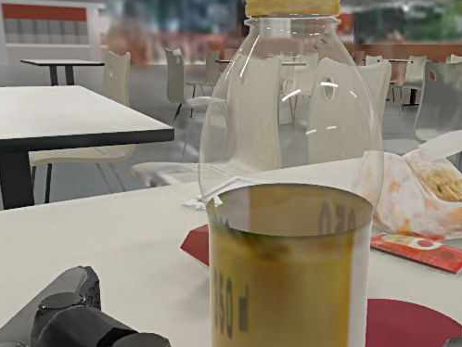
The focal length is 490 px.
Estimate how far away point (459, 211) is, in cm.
41.1
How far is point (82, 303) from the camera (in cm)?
8.8
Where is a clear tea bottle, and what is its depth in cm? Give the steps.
Location: (295, 257)
Edge pixels: (202, 198), (379, 198)
Apparent size = 379 - 202 = 177 px
Actual size ≈ 5.5 cm
Distance = focal length · actual size / apparent size = 490 · 5.5 / 177 = 15.2 cm
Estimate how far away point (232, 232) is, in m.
0.151
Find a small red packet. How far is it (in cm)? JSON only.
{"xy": [413, 251], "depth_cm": 38.4}
